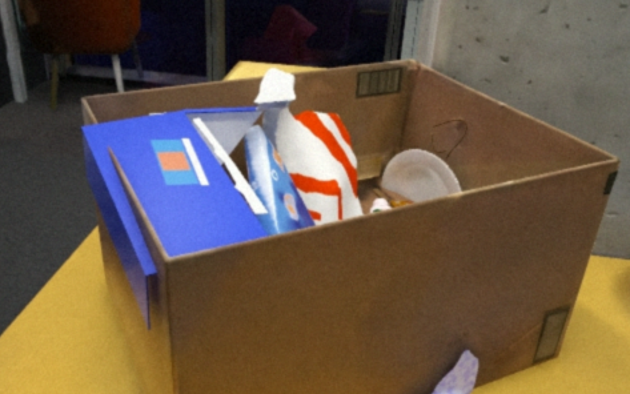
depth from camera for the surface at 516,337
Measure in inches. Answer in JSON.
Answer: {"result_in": 28}
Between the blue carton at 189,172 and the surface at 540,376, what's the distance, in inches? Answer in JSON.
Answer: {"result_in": 19}
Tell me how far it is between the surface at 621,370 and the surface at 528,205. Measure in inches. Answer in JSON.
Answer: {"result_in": 12}
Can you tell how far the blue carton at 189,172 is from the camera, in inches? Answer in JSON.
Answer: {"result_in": 23}
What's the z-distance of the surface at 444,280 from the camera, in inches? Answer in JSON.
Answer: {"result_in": 24}
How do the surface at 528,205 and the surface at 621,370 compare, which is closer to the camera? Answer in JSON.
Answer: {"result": "surface at 528,205"}
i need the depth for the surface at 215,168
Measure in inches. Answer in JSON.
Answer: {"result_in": 24}
